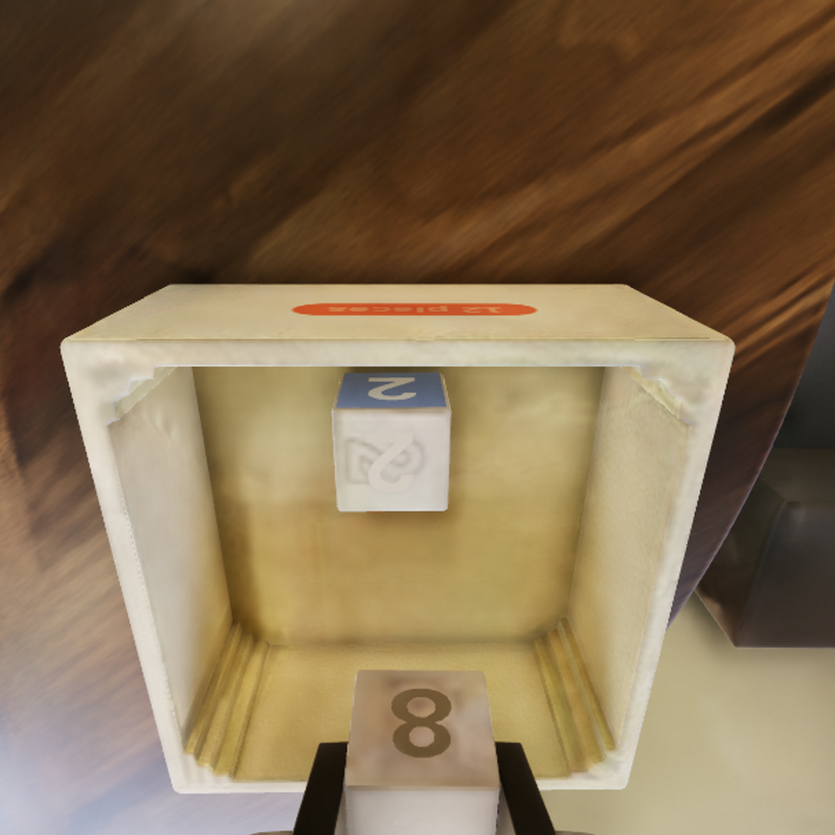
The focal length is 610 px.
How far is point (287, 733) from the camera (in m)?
0.18
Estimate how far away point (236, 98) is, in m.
0.15
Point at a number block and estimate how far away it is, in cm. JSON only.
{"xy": [392, 426], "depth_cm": 15.0}
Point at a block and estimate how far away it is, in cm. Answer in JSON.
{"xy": [404, 717], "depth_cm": 12.6}
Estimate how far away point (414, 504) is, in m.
0.16
